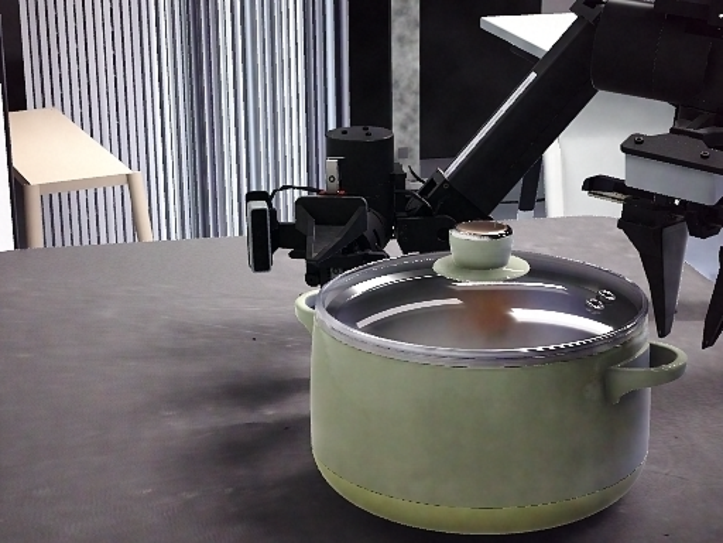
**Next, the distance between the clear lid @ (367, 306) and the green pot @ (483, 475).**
14.3 cm

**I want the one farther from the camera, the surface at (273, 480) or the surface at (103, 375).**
The surface at (103, 375)

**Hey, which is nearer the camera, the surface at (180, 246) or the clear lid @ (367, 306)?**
The clear lid @ (367, 306)

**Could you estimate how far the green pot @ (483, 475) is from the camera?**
105.0 cm

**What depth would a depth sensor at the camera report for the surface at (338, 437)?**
110.1 cm

